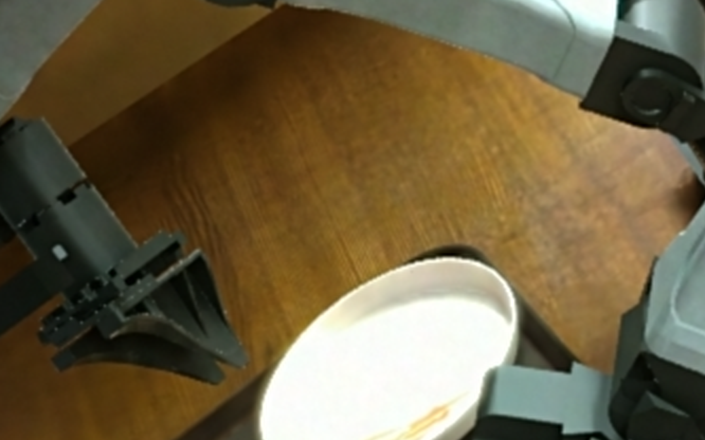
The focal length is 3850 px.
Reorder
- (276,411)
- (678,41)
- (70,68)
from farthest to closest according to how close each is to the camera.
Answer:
(70,68) → (276,411) → (678,41)

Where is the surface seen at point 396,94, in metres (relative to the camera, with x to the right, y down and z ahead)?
(0.031, -0.089, 2.713)

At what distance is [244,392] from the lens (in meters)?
2.52

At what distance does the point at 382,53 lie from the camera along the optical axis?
2760mm

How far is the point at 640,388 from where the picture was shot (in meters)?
1.86

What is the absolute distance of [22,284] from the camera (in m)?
2.35

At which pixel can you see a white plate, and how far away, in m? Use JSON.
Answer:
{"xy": [405, 322], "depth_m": 2.502}

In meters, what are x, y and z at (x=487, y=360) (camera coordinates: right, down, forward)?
(0.085, 0.089, 2.428)

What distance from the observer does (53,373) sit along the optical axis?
2.69 meters

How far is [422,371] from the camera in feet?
8.06

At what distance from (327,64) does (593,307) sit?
438 mm

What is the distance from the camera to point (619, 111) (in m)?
2.31

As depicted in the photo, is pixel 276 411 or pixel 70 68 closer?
pixel 276 411

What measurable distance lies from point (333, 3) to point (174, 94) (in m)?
0.59

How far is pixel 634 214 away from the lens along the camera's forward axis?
2.47 m

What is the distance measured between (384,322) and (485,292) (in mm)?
79

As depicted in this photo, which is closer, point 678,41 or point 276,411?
point 678,41

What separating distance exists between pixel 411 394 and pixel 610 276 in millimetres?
147
